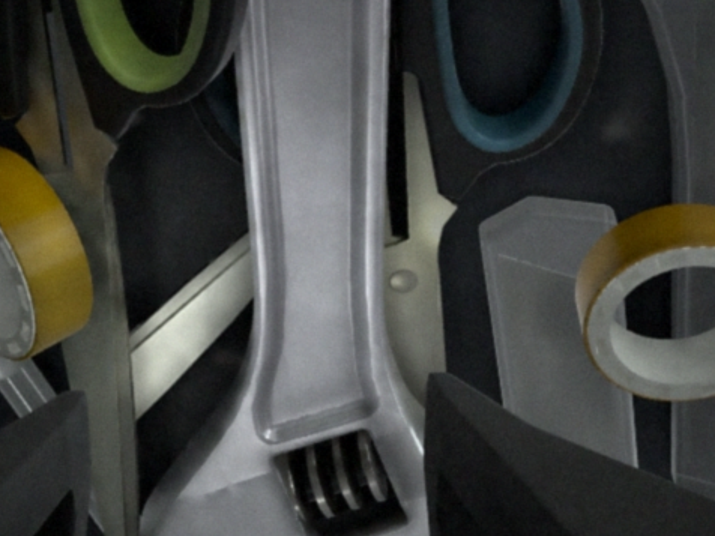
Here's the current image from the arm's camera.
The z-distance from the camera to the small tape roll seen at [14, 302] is 9.5 in.
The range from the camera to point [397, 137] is 9.4 in.
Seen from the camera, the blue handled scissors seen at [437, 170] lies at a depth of 9.2 in.
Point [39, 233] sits 8.5 in from the camera.
